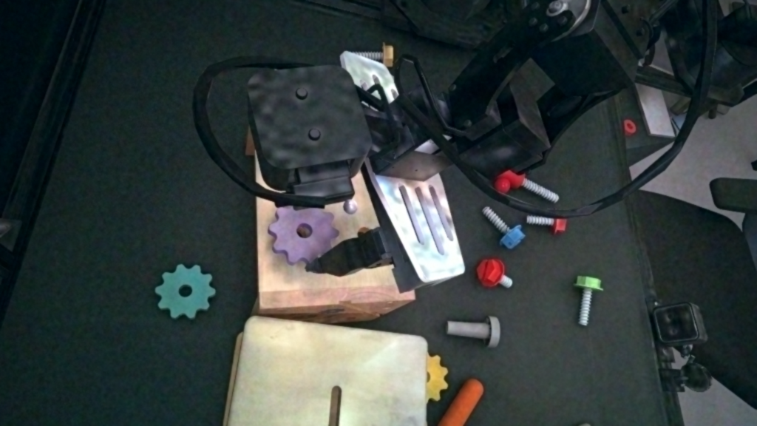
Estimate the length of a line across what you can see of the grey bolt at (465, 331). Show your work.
Physical span ≈ 5.8 cm
Opposite edges: (445, 331), (500, 331)
Span in the image = 500 - 445 = 55 px
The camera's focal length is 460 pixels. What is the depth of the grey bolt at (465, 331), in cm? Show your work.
Depth = focal length × physical span / span in the image = 460 × 5.8 / 55 = 48.5 cm
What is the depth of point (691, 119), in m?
0.221
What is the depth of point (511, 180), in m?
0.602
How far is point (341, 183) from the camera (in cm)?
19.5
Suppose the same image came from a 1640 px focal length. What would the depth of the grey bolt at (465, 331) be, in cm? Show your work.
Depth = focal length × physical span / span in the image = 1640 × 5.8 / 55 = 172.9 cm
